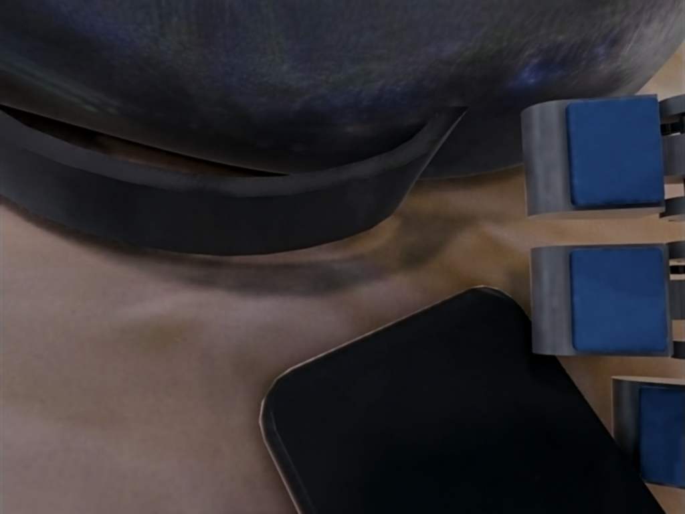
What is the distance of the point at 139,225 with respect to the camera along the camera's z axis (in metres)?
0.135

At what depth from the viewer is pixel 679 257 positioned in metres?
0.129

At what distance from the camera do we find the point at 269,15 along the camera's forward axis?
0.142 m

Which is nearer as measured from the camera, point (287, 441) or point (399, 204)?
point (287, 441)

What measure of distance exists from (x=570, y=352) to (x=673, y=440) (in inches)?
1.45

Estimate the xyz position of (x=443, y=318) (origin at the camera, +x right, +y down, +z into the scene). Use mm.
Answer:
(25, 15, 144)

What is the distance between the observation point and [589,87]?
0.528 ft

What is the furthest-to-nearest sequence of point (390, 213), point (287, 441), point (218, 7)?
point (390, 213) → point (218, 7) → point (287, 441)

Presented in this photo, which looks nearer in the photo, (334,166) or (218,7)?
(218,7)

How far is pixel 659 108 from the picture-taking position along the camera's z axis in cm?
13.1

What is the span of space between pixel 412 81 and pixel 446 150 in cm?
2.7

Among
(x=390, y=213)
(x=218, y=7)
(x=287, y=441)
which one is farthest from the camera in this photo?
(x=390, y=213)

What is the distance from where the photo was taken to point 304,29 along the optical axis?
0.468 ft

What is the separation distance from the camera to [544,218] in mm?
135

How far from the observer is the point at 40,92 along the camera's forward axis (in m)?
0.141

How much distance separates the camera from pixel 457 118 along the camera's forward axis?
0.491ft

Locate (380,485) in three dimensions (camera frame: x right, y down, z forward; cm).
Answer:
(0.8, 4.7, 11.9)

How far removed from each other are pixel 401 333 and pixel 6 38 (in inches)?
4.34

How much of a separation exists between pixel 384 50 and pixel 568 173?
0.176ft

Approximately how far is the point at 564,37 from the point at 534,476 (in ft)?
0.352

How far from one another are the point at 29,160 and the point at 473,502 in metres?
0.117

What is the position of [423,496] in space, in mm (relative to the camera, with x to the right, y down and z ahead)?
(17, 50, 121)

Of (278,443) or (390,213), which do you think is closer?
(278,443)
